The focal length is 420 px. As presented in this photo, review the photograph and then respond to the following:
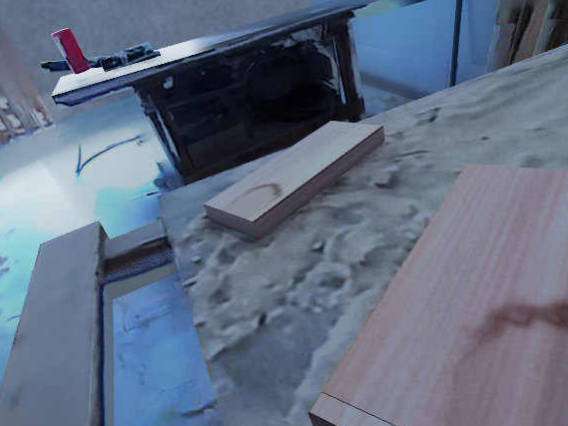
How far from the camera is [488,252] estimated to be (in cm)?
18.7

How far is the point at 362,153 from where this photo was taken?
431 millimetres

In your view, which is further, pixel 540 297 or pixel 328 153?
pixel 328 153

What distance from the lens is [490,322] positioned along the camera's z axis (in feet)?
0.51

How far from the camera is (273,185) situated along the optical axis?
391 millimetres

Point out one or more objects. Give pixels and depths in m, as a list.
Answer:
- short wooden block (296, 174): 0.398 m

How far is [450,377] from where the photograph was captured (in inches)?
5.54

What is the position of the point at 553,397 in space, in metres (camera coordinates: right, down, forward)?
(0.085, 0.058, 0.127)

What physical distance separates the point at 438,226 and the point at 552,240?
50 mm

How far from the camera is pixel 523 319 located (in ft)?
0.50

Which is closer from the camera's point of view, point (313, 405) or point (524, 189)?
point (313, 405)

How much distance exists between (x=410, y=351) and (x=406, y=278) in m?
0.04

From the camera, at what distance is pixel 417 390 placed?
14.0 cm

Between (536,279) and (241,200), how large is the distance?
26.0 cm

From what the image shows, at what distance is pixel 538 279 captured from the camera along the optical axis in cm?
16.7

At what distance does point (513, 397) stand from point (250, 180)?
0.32 meters

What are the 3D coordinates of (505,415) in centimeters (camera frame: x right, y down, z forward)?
(6.9, 6.3, 12.6)

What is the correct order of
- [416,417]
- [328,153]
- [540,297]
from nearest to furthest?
[416,417] → [540,297] → [328,153]
